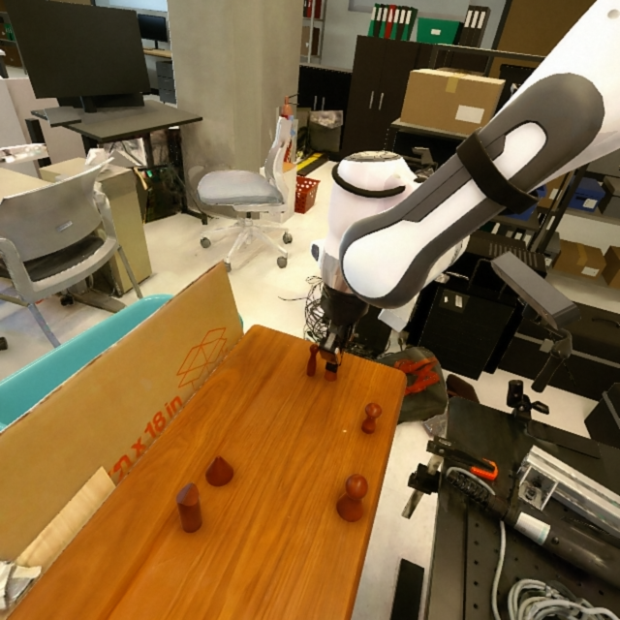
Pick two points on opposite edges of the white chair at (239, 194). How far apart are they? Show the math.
True size: about 51.9 cm
Edge pixels: (196, 194), (288, 194)
Size in pixels = 288 - 196 = 92 px
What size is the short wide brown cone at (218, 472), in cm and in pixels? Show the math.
True size: about 3.7 cm
Edge pixels: (209, 465), (229, 481)
Size in pixels = sqrt((229 - 209)^2 + (481 - 465)^2) = 26 px
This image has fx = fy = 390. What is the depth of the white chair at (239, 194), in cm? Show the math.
Depth = focal length * true size / size in pixels = 390 * 51.9 / 92 = 220.0 cm
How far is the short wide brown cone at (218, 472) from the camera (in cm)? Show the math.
Depth = focal length * true size / size in pixels = 390 * 3.7 / 26 = 55.5 cm
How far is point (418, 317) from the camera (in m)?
1.877
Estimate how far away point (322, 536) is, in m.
0.508
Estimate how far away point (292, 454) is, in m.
0.599
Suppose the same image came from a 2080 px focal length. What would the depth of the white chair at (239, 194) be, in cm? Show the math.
Depth = focal length * true size / size in pixels = 2080 * 51.9 / 92 = 1173.4 cm
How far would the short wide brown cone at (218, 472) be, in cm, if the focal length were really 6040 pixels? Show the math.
Depth = focal length * true size / size in pixels = 6040 * 3.7 / 26 = 859.5 cm
